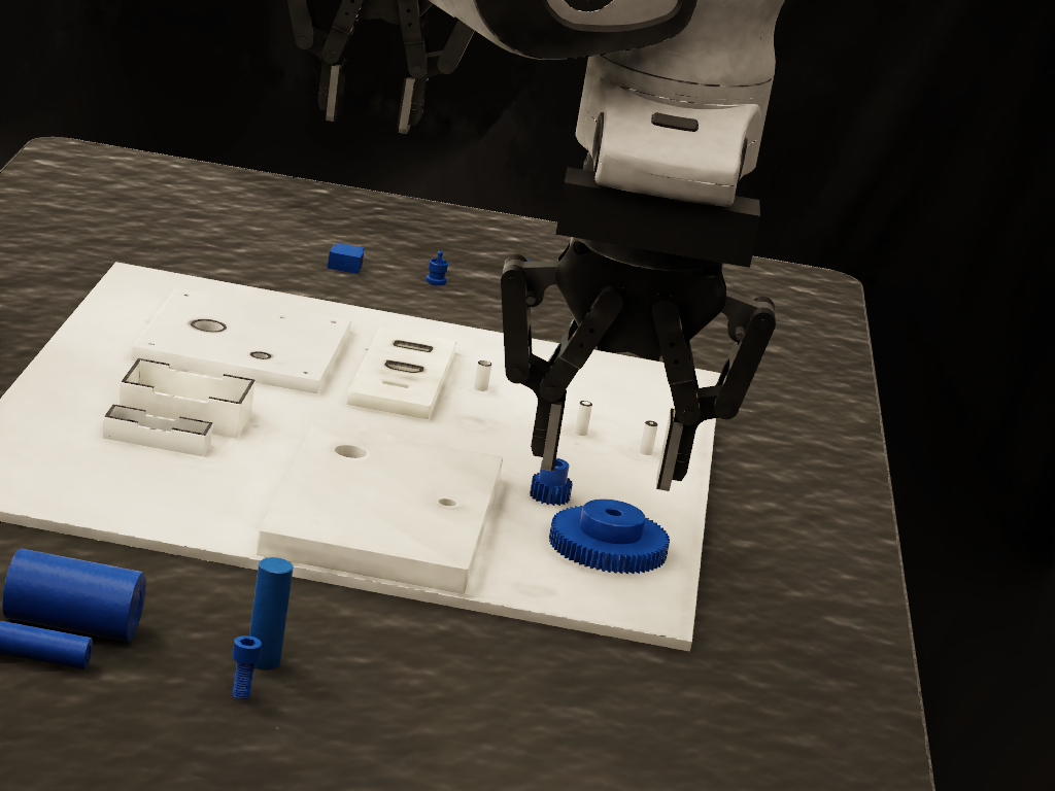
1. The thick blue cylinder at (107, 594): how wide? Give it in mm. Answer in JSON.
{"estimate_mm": 32}
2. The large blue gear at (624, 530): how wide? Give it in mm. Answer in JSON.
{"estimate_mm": 61}
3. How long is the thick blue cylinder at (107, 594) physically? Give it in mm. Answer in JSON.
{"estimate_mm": 63}
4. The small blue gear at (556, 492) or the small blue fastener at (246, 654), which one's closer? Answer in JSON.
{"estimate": "small blue fastener"}
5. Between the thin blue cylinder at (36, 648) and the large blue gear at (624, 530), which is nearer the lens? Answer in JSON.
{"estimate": "thin blue cylinder"}
